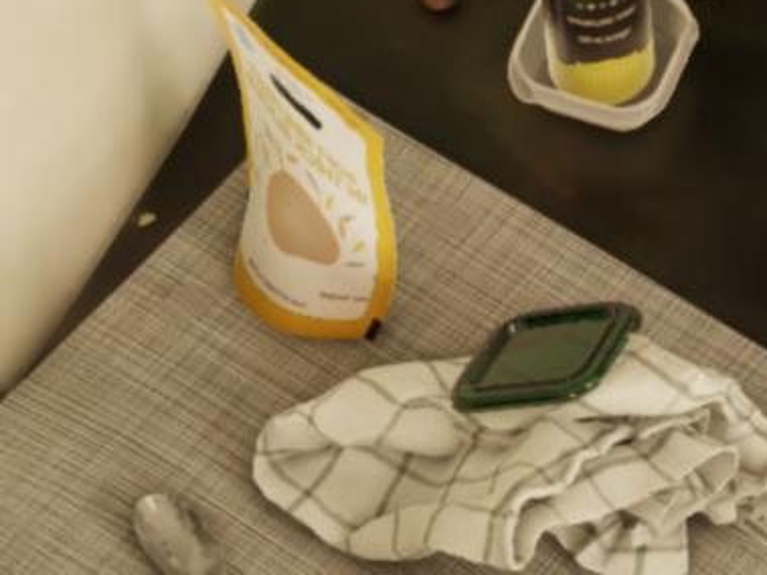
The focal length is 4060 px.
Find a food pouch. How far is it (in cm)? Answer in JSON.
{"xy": [343, 282], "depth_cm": 207.4}
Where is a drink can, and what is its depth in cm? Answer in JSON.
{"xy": [606, 35], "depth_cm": 212.5}
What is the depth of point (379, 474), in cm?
203.6
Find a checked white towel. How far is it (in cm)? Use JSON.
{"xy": [689, 452], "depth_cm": 200.4}
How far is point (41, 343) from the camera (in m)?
2.125
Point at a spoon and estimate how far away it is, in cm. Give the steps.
Pixel: (166, 515)
Opposite edges: (154, 560), (202, 521)
Size in the image = sqrt((202 - 154)^2 + (560 - 521)^2) = 62 px
True size: about 3.1 cm
Depth = focal length * true size / size in the image = 4060 * 3.1 / 62 = 203.0 cm
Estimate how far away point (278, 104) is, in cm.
203.0
